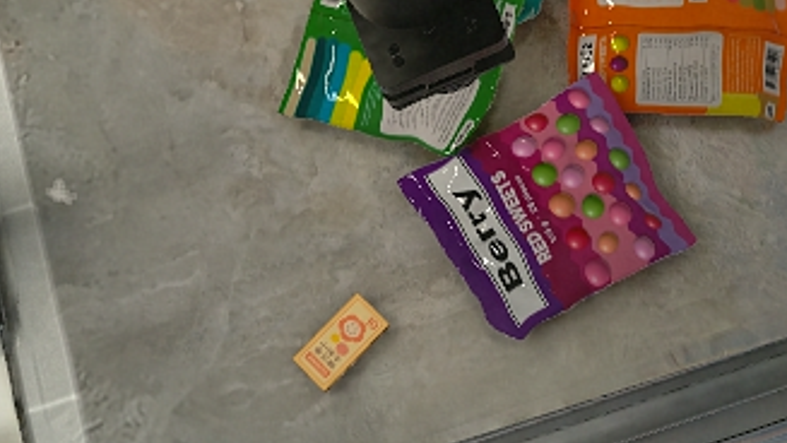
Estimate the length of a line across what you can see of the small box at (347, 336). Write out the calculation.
Real size ≈ 6.1 cm
Edge pixels: (309, 375), (375, 309)
Size in the image = √((375 − 309)² + (375 − 309)²) = 93 px
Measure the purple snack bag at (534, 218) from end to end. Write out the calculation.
Real size ≈ 14.9 cm
Edge pixels: (452, 264), (647, 156)
Size in the image = √((647 − 452)² + (264 − 156)²) = 223 px
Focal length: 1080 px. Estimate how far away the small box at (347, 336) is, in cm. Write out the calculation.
Distance from the camera = focal length × real size ÷ size in the image = 1080 × 6.1 ÷ 93 = 70.8 cm
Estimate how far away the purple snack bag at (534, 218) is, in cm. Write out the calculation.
Distance from the camera = focal length × real size ÷ size in the image = 1080 × 14.9 ÷ 223 = 72.2 cm
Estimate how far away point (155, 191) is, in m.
0.764
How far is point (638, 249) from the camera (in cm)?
70.1
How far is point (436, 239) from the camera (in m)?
0.743
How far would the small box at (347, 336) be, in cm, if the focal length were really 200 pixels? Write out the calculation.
Distance from the camera = focal length × real size ÷ size in the image = 200 × 6.1 ÷ 93 = 13.1 cm
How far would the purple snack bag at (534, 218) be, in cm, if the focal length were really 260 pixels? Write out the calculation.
Distance from the camera = focal length × real size ÷ size in the image = 260 × 14.9 ÷ 223 = 17.4 cm
